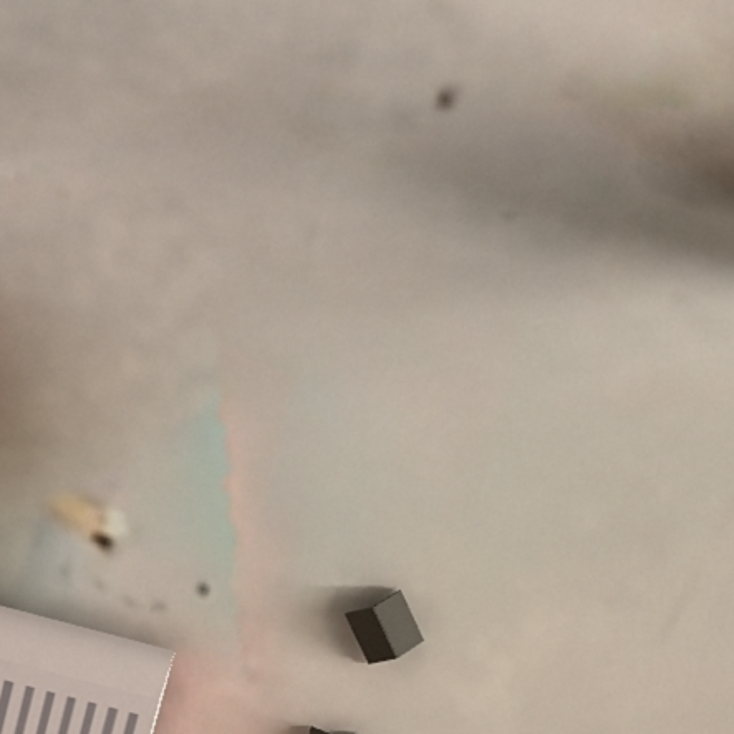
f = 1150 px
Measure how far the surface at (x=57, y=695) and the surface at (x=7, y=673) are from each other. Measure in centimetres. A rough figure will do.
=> 1
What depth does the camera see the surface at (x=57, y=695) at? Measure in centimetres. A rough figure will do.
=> 20
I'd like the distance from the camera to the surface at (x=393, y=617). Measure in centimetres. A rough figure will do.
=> 22
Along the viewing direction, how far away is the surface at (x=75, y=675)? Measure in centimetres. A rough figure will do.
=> 20
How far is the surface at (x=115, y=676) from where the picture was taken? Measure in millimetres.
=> 200
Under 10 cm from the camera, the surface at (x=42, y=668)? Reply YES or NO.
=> NO
